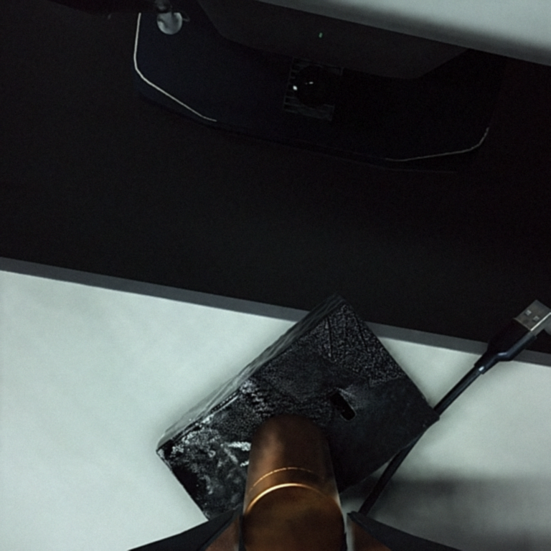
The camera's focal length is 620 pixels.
Looking at this photo, what's the depth of the black usb cable seen at column 498, row 350?
a) 27.6 cm
b) 46.6 cm
c) 133.4 cm
d) 78.9 cm
=> a) 27.6 cm
Taking depth into account, what's the distance between the black usb cable seen at column 498, row 350 and the copper coloured cylinder seen at column 295, row 430?
a) 10.2 cm
b) 63.7 cm
c) 34.6 cm
d) 18.8 cm
=> a) 10.2 cm
How much larger is the depth of the surface at column 527, row 308 than that of the copper coloured cylinder seen at column 295, row 430?
a) 4.1 cm
b) 2.9 cm
=> a) 4.1 cm
How far away from the viewer does the surface at column 382, row 34 sit?
a) 66.8 cm
b) 25.7 cm
c) 41.4 cm
d) 107.8 cm
=> a) 66.8 cm
Out of the surface at column 372, row 547 and the surface at column 547, row 379, which is closer in?
a) the surface at column 547, row 379
b) the surface at column 372, row 547
=> b) the surface at column 372, row 547
Quick one: depth of the surface at column 276, row 395?
a) 25.8 cm
b) 6.1 cm
c) 16.0 cm
d) 9.9 cm
=> a) 25.8 cm
